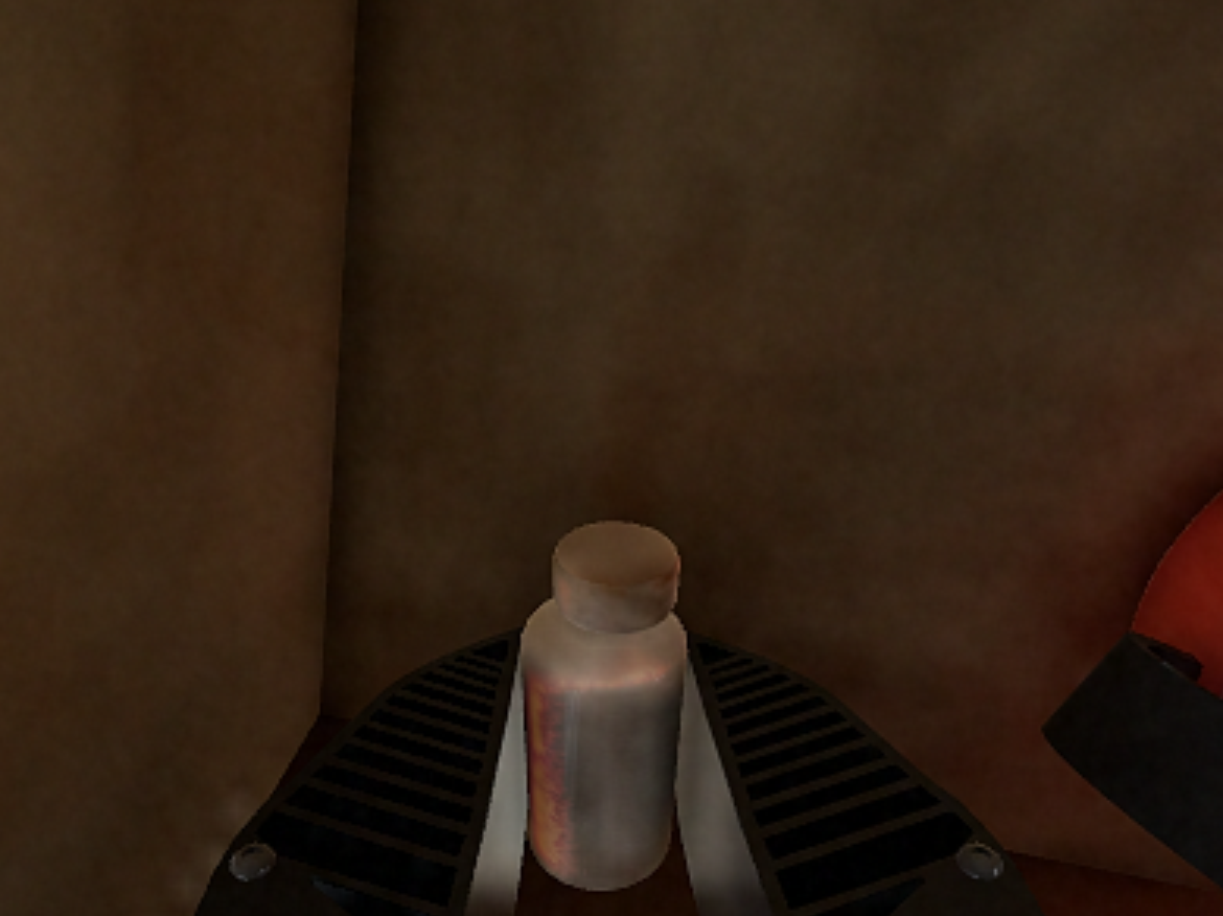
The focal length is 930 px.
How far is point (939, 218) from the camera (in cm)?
13.2
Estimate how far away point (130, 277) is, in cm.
8.4
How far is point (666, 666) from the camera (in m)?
0.109
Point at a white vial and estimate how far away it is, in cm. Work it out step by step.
Pixel: (603, 754)
Endpoints: (524, 705), (682, 705)
Apparent size = 682 - 524 = 158 px
Actual size ≈ 1.9 cm
Depth = focal length × actual size / apparent size = 930 × 1.9 / 158 = 11.2 cm
